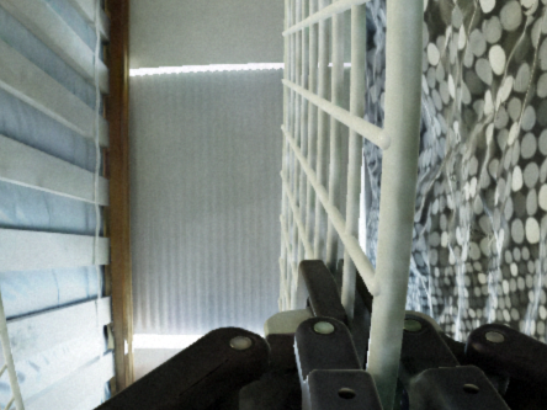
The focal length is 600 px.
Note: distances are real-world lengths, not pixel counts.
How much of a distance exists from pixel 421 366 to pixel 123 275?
1510 millimetres

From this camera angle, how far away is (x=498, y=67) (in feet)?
1.967

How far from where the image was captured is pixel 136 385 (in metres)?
0.101

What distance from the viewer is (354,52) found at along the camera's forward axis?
0.127 meters

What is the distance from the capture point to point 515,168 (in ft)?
1.727

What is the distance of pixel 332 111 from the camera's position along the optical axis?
0.503 feet

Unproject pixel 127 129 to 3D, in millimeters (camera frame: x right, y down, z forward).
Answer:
(-391, -208, 1597)

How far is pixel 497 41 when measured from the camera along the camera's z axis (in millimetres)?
591

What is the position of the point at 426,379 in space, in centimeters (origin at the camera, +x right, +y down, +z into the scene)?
(2.8, 3.1, 10.3)

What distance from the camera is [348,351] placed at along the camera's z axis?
116 millimetres

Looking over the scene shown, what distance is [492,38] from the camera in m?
0.597

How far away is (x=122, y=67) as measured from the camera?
63.00 inches

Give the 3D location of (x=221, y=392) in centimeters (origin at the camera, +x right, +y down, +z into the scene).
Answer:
(-1.0, 3.5, 10.8)
